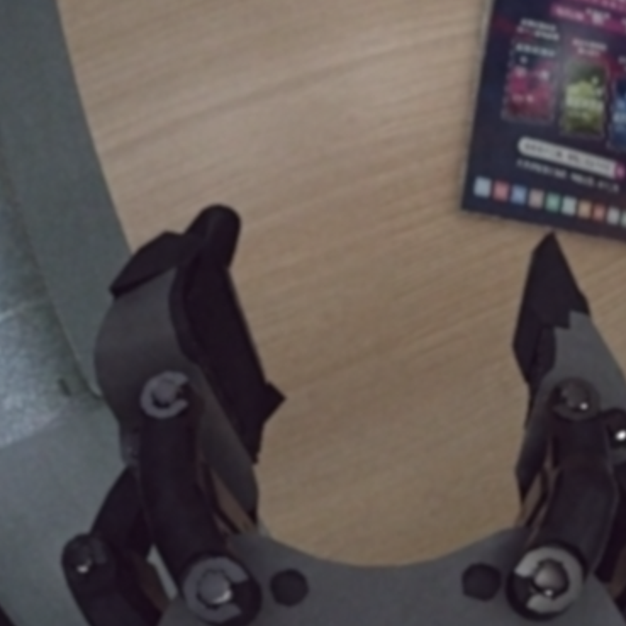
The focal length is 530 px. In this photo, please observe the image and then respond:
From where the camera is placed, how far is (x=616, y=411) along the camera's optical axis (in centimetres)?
8.3

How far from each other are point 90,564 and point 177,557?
0.082 feet

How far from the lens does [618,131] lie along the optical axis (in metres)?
0.344

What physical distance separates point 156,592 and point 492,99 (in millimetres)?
350

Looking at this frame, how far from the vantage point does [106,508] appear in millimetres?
91

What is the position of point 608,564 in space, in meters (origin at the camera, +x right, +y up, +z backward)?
(0.435, -0.408, -0.668)

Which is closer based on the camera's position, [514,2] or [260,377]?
[260,377]

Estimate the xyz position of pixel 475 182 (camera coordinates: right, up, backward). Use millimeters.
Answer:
(110, 89, -339)

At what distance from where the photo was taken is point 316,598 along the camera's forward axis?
65mm

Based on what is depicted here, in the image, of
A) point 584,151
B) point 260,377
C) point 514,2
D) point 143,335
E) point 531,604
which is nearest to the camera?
point 531,604

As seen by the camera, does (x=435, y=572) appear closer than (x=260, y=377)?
Yes

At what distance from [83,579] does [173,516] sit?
1.06 inches

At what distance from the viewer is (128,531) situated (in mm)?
87

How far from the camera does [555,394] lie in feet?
0.266

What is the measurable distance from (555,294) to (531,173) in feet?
0.910

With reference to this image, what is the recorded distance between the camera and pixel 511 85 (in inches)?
12.97

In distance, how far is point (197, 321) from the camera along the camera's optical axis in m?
0.096
